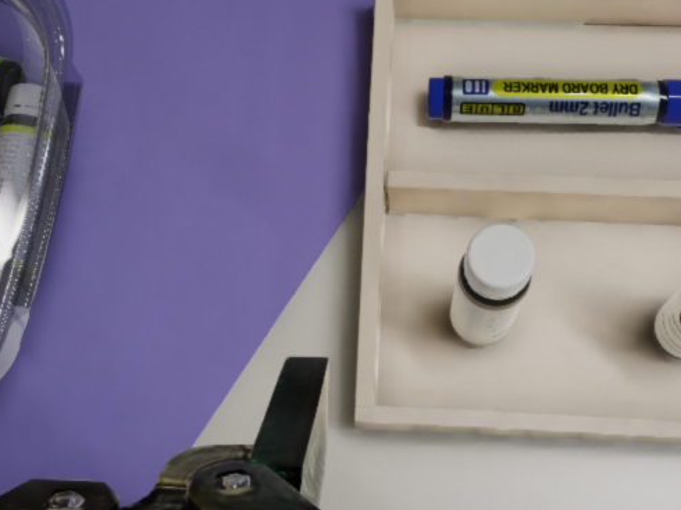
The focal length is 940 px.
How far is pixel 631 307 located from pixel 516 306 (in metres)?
0.075

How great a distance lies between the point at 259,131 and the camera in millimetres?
394

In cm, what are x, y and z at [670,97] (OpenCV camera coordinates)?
(13.0, -6.2, 36.6)

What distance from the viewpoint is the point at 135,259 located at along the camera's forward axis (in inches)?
14.96

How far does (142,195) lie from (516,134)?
0.510 ft

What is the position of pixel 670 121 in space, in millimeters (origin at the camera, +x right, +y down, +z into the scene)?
(132, -53, 371)

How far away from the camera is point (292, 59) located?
404 mm

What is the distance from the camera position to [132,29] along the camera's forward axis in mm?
413

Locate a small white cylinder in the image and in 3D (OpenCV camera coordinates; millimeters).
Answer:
(676, 330), at (120, 27, 327)

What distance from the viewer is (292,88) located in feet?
1.312

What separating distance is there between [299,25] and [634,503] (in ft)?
0.785

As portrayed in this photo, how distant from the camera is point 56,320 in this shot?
14.73 inches

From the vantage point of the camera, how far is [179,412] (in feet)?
1.178

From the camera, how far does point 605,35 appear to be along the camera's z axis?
0.397 metres

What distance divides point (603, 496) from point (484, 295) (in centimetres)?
10.4

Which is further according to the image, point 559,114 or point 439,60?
point 439,60

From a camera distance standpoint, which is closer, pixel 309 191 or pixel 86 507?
pixel 86 507

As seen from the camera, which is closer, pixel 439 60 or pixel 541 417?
pixel 541 417
